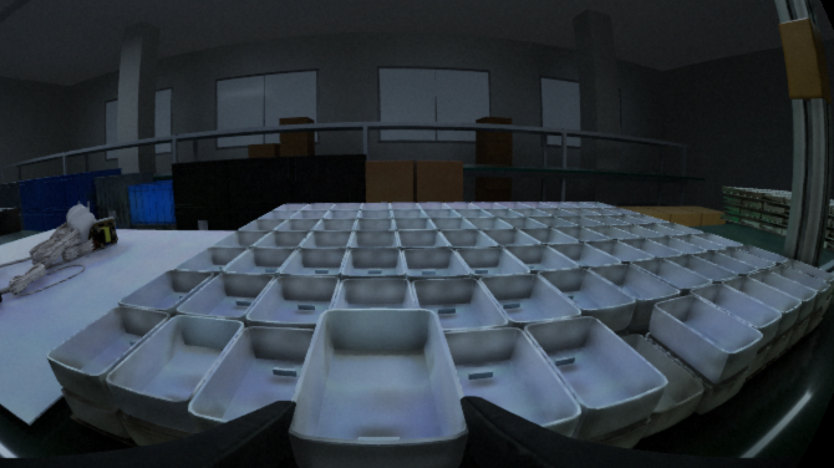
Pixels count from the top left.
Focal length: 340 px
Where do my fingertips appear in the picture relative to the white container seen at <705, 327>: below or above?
below
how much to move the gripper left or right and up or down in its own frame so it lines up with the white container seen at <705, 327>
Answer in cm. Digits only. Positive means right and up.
17.6, -1.7
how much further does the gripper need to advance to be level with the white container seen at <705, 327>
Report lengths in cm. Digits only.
4.5
